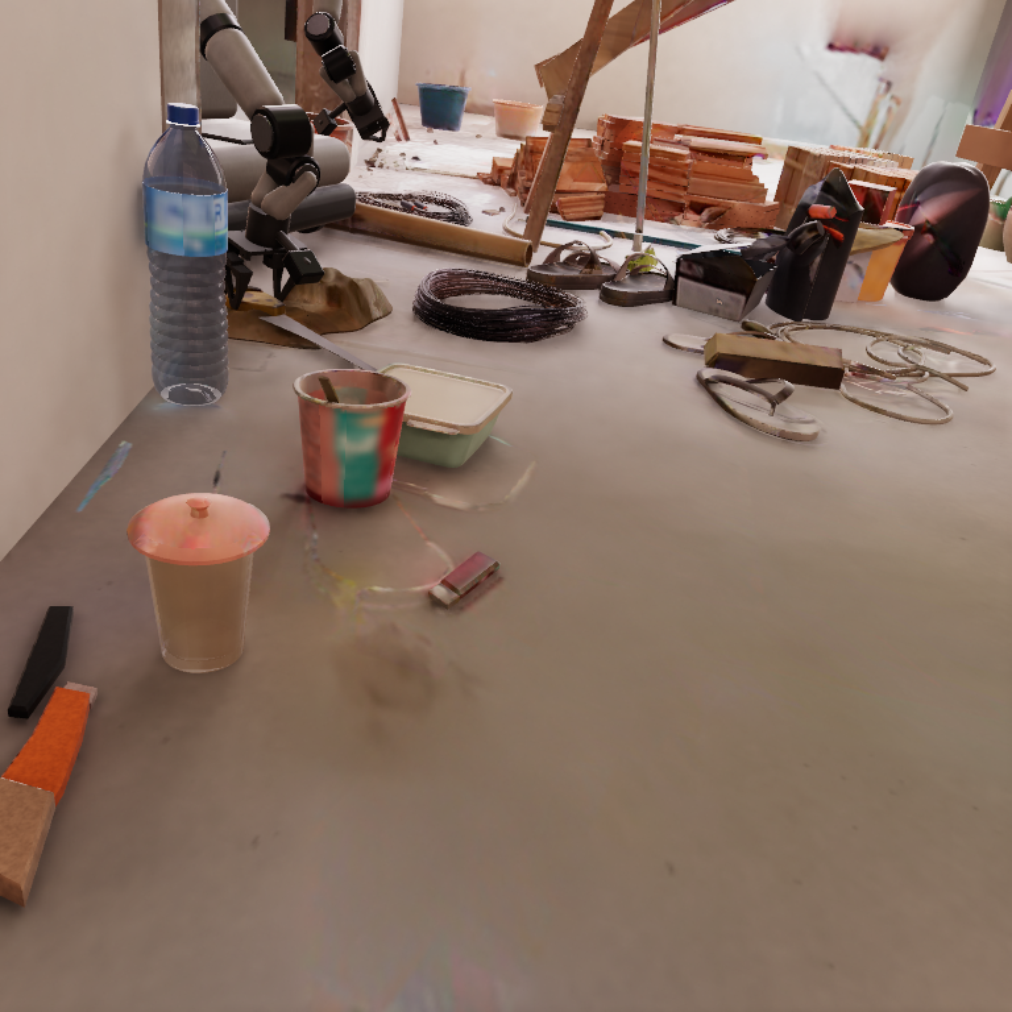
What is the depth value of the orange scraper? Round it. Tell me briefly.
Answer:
It's 53cm away.
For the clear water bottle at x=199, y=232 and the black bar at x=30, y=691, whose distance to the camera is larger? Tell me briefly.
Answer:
The clear water bottle sits farther back.
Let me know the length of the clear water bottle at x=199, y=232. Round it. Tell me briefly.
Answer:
Best guess, 29cm.
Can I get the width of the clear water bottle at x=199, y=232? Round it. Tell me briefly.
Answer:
Looks like 8cm.
